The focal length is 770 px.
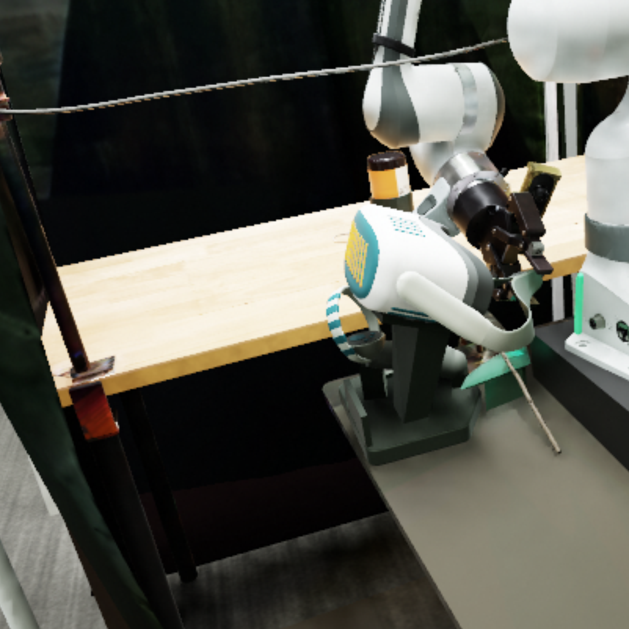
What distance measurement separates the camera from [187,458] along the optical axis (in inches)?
83.16

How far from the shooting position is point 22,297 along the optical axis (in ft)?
2.263

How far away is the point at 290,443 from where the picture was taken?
2.097m

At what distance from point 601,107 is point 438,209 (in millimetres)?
928

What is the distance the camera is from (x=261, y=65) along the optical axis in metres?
1.735

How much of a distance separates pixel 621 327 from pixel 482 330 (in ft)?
0.494

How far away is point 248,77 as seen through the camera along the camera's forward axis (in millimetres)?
1748

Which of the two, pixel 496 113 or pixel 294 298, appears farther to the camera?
pixel 294 298

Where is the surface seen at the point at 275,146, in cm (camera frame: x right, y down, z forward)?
(-8.4, -38.2, 180.2)

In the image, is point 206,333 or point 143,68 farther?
point 143,68

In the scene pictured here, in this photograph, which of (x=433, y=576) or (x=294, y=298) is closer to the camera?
(x=433, y=576)

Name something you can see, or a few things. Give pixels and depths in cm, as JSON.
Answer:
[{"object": "headset", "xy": [388, 250], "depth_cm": 71.6}, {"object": "dark jar", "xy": [388, 176], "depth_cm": 138.1}]

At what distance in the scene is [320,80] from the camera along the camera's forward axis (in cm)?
176.5

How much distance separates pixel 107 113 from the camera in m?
1.784

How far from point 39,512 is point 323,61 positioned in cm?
141.8

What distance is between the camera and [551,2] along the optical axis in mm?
657

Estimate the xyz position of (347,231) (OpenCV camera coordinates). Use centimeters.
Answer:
(6.6, -15.8, 148.0)

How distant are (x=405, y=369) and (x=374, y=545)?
3.544 feet
